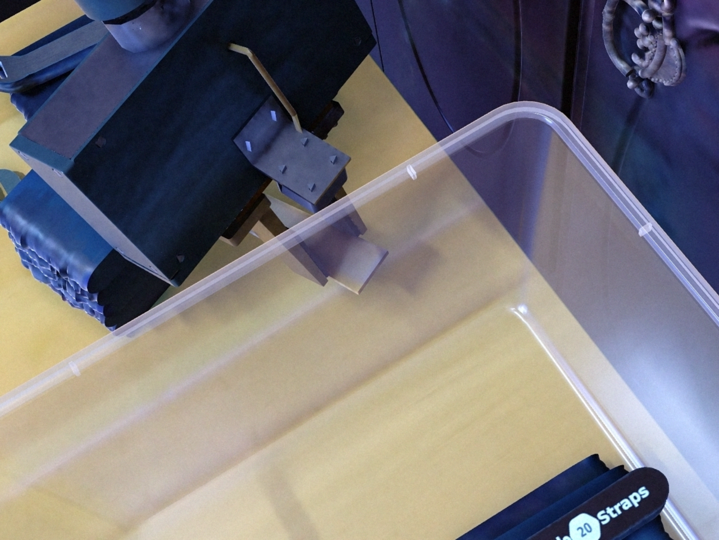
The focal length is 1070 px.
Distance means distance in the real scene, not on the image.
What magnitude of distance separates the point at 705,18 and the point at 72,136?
0.300m

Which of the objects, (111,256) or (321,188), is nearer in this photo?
(321,188)

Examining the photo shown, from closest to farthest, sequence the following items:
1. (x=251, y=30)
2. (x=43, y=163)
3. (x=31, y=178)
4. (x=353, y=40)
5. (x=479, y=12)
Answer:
(x=43, y=163) < (x=251, y=30) < (x=353, y=40) < (x=31, y=178) < (x=479, y=12)

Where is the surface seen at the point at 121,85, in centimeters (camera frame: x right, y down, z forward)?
(-9.5, -7.3, 42.6)

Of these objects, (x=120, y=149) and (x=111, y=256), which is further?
(x=111, y=256)

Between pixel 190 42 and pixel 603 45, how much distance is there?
0.282 meters

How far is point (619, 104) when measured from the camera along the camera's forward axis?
0.644 meters

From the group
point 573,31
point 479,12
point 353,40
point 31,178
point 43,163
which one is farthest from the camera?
point 479,12

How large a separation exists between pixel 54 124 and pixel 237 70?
0.079 m

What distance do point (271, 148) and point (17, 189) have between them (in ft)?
0.487

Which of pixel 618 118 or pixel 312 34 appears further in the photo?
pixel 618 118

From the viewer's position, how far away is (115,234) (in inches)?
17.89

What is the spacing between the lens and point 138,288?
0.571m

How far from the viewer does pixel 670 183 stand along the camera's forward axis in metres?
0.644

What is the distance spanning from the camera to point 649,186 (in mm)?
673

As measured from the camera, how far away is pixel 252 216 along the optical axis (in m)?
0.490

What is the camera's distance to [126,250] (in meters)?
0.471

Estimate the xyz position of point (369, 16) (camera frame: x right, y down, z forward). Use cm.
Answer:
(1.0, -26.6, 112.7)

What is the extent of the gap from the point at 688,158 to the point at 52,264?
352mm

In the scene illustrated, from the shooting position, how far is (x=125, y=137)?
424 mm

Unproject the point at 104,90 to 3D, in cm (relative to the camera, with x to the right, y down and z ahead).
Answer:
(-10.2, -7.1, 42.9)

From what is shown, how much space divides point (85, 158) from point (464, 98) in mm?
642

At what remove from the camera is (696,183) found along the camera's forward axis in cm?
61.6
